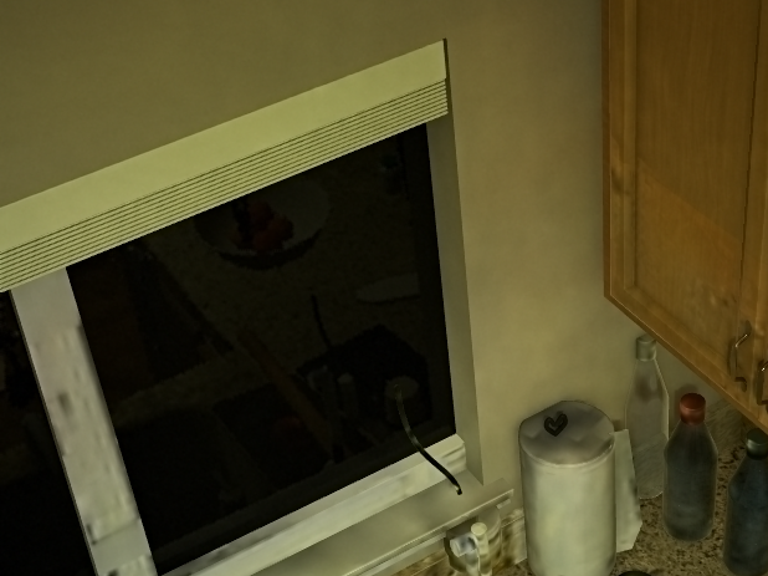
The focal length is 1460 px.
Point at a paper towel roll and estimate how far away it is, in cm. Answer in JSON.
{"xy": [600, 492], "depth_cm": 229.9}
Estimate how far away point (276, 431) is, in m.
2.135
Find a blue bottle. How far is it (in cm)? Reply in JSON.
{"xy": [759, 521], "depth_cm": 232.8}
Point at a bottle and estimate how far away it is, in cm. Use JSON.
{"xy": [696, 489], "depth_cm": 240.2}
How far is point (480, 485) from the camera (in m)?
2.357
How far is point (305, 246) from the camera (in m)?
1.979
